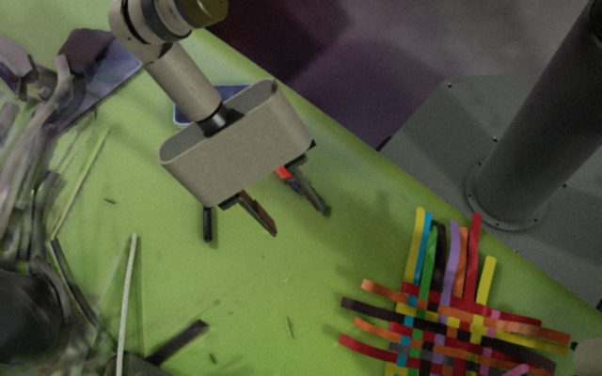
Question: How much distance separates the camera from the multicoloured woven mat at (467, 318)?
Answer: 82.8 cm

Question: Can you tell how far the long thin strips at (31, 173) is from the camera?
Answer: 90.0 cm

Question: Let me know the depth of the spot at (356, 195).
Answer: 90.9 cm

